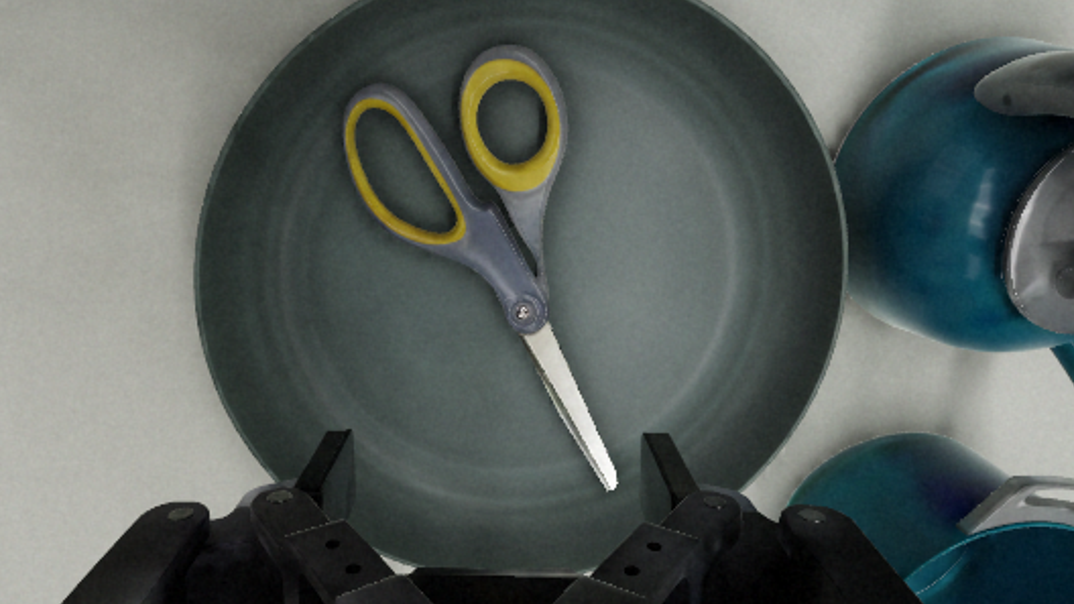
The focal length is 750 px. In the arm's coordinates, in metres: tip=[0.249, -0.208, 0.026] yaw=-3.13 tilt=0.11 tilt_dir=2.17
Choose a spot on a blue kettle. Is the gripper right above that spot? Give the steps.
Blue kettle: at (916, 141)
Spot straight below the gripper: (483, 314)
Gap right in the picture ≈ 0.158 m
Gap up in the picture ≈ 0.075 m
Picture right, in the arm's axes = (cos(yaw), sin(yaw)) = (cos(-3.13), sin(-3.13)) = (-1.000, -0.012)
Picture up, in the arm's axes = (-sin(yaw), cos(yaw)) = (0.012, -1.000)
Move = gap right × picture right + gap up × picture up = 0.158 × (-1.000, -0.012) + 0.075 × (0.012, -1.000) = (-0.157, -0.077) m
New position = tip + move = (0.249, -0.208) + (-0.157, -0.077) = (0.092, -0.285) m
Distance to move = √((-0.157)² + (-0.077)²) = 0.175 m
Lined up (within 0.02 m)? 0.175 ≥ 0.02, so no
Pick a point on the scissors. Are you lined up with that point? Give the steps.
Scissors: at (485, 245)
Spot straight below the gripper: (483, 314)
Gap right in the picture ≈ 0.000 m
Gap up in the picture ≈ 0.033 m
Picture right, in the arm's axes = (cos(yaw), sin(yaw)) = (cos(-3.13), sin(-3.13)) = (-1.000, -0.012)
Picture up, in the arm's axes = (-sin(yaw), cos(yaw)) = (0.012, -1.000)
Move = gap right × picture right + gap up × picture up = 0.000 × (-1.000, -0.012) + 0.033 × (0.012, -1.000) = (0.000, -0.033) m
New position = tip + move = (0.249, -0.208) + (0.000, -0.033) = (0.249, -0.241) m
Distance to move = √(0.000² + (-0.033)²) = 0.033 m
Lined up (within 0.02 m)? 0.033 ≥ 0.02, so no
